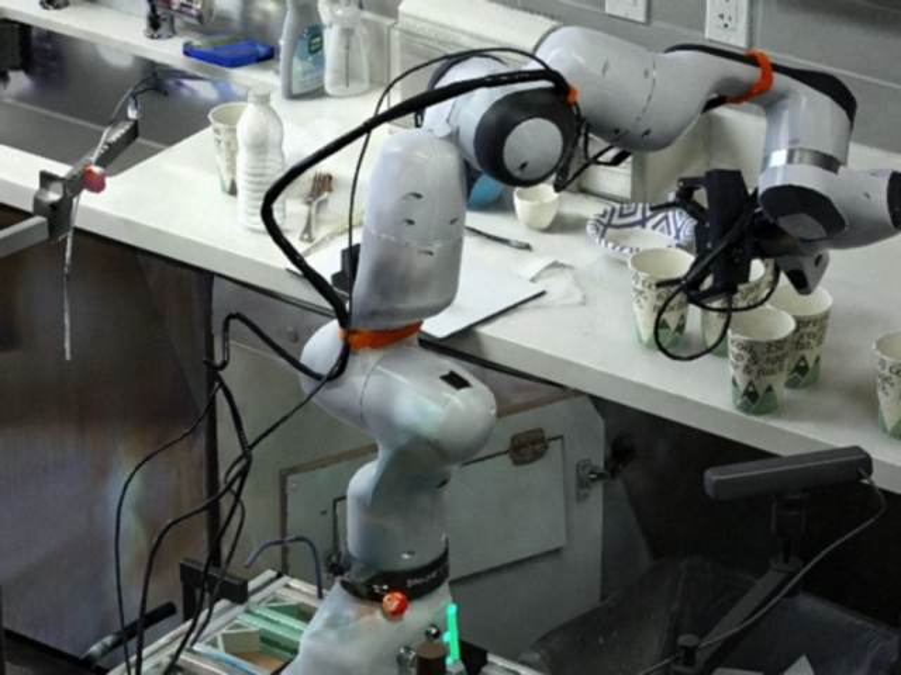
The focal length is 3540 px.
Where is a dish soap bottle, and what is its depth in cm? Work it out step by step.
Pixel: (309, 40)
Endpoints: (281, 49), (323, 49)
Apparent size = 323 - 281 = 42 px
True size ≈ 6.5 cm
Depth = focal length × true size / apparent size = 3540 × 6.5 / 42 = 547.9 cm
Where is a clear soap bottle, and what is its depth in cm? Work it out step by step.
Pixel: (348, 38)
Endpoints: (328, 48), (365, 48)
Apparent size = 365 - 328 = 37 px
True size ≈ 5.6 cm
Depth = focal length × true size / apparent size = 3540 × 5.6 / 37 = 535.8 cm
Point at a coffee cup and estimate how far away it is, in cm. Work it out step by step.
Pixel: (759, 331)
Endpoints: (746, 413), (766, 306)
Apparent size = √((766 - 746)² + (413 - 306)²) = 109 px
True size ≈ 13.6 cm
Depth = focal length × true size / apparent size = 3540 × 13.6 / 109 = 441.7 cm
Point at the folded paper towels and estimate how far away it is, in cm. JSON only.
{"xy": [437, 10], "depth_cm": 510.7}
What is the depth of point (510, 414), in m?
4.50
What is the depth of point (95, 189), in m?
4.01
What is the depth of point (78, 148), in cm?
553.2
